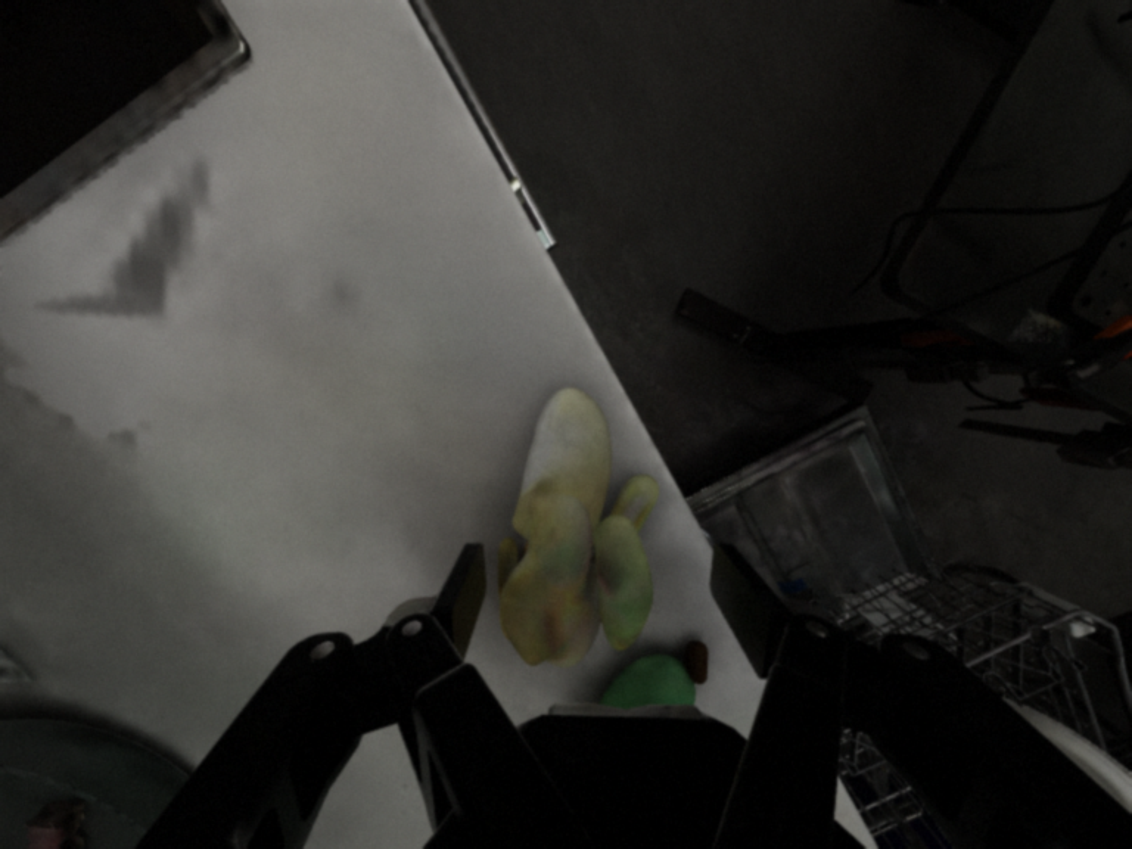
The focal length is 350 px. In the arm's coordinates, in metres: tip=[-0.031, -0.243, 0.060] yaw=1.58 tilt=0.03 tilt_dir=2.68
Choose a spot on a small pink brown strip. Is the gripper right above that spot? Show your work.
Small pink brown strip: at (65, 818)
Spot straight below the gripper: (590, 522)
Error right in the picture ≈ -0.343 m
Error up in the picture ≈ -0.224 m
Picture right, in the arm's axes = (cos(yaw), sin(yaw)) = (cos(1.58), sin(1.58)) = (-0.009, 1.000)
Picture up, in the arm's axes = (-sin(yaw), cos(yaw)) = (-1.000, -0.009)
Move = error right × picture right + error up × picture up = -0.343 × (-0.009, 1.000) + (-0.224) × (-1.000, -0.009) = (0.227, -0.341) m
Goal = tip + move = (-0.031, -0.243) + (0.227, -0.341) = (0.196, -0.584) m
Distance to move = √(0.227² + (-0.341)²) = 0.410 m
Lined up (within 0.02 m)? 0.410 ≥ 0.02, so no
